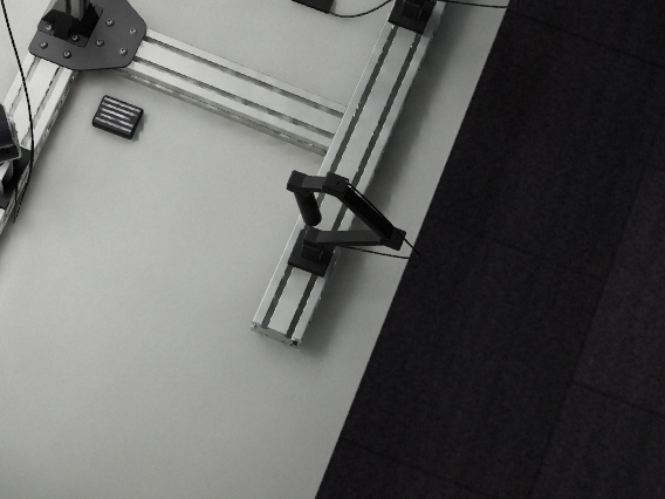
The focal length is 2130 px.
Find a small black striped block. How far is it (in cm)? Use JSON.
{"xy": [129, 120], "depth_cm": 336.7}
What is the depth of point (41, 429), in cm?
318.6
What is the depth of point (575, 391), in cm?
406.6
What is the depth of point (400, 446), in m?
4.001
